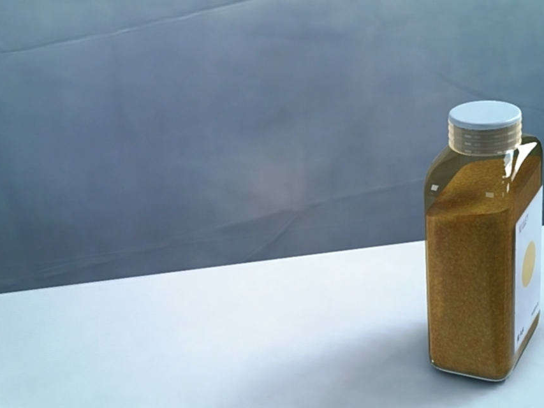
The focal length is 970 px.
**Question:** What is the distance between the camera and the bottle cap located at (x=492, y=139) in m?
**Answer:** 0.538 metres

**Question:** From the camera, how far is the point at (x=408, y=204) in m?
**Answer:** 1.111 metres

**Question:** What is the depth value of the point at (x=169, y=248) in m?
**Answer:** 1.099 metres

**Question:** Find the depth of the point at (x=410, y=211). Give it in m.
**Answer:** 1.114 metres

